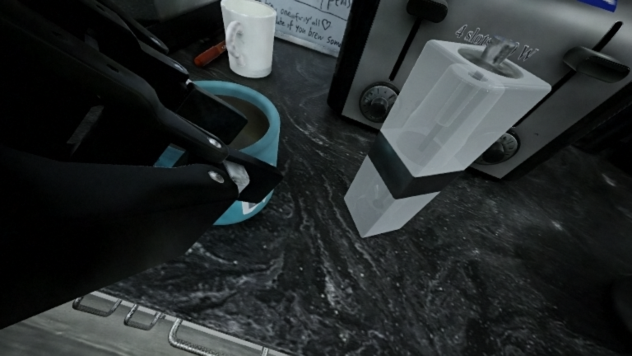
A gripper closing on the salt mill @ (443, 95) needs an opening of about 0.066 m.
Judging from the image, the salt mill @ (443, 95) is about 0.147 m long.
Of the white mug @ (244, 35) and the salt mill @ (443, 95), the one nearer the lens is the salt mill.
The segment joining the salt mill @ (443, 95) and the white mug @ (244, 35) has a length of 0.284 m.
